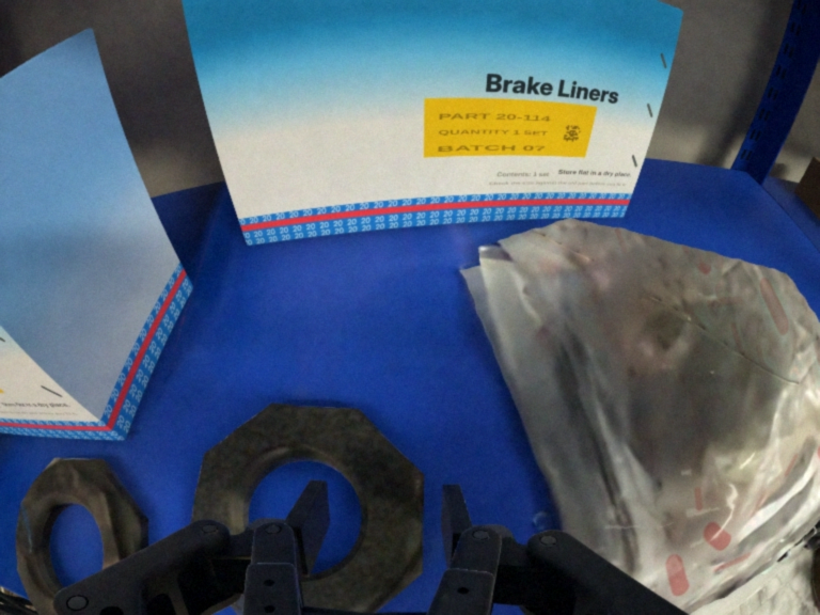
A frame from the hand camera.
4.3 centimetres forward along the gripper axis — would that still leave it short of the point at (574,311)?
Yes

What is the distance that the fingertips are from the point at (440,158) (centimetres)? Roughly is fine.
21

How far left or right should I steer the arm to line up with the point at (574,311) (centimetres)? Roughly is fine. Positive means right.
+11

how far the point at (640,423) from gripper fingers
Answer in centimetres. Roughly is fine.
12

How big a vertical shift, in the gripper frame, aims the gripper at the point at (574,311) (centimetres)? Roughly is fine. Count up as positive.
+8

